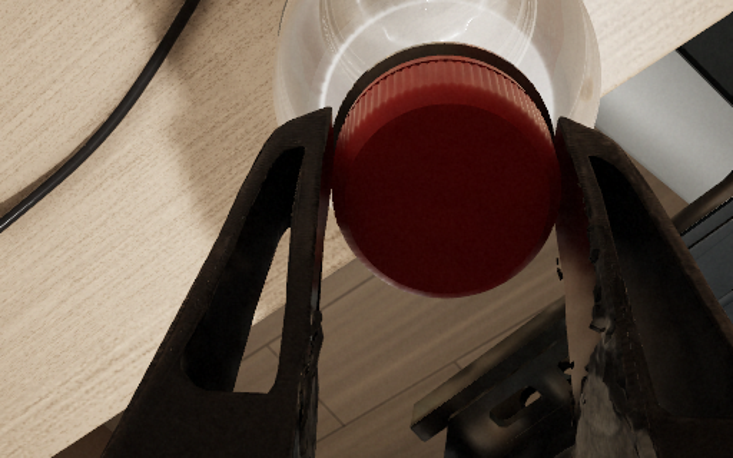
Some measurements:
How far to the left or right of where the gripper is pointing is the black cable at (12, 218) in cm? Answer in JSON. Use signs: + is right.

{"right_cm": -16.6}

How far should I advance the hand so its fingertips are level with the black cable at (12, 218) in cm? Answer in JSON.

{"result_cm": 16.5}

